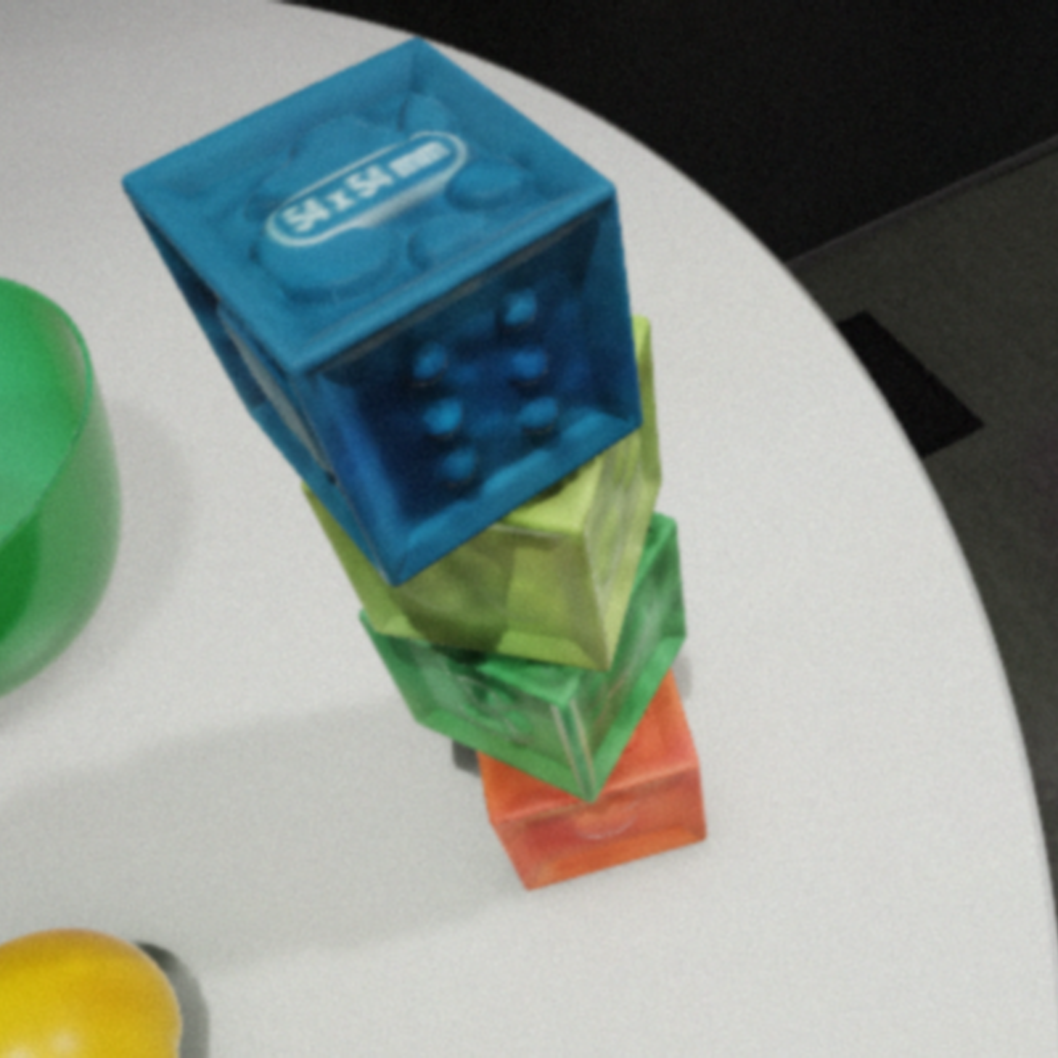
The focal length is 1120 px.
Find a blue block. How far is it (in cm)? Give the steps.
Position in the image: (416, 199)
Opposite edges: (311, 85), (539, 492)
Apparent size = √((539 − 311)² + (492 − 85)²) = 467 px
Physical size ≈ 7.5 cm
Depth = focal length × physical size ÷ apparent size = 1120 × 7.5 ÷ 467 = 18.0 cm
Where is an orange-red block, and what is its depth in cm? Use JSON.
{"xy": [667, 792], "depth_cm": 29.8}
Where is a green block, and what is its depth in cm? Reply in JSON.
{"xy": [591, 710], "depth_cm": 26.1}
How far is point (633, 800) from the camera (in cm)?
29.5
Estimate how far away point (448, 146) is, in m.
0.169
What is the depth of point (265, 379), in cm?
16.7
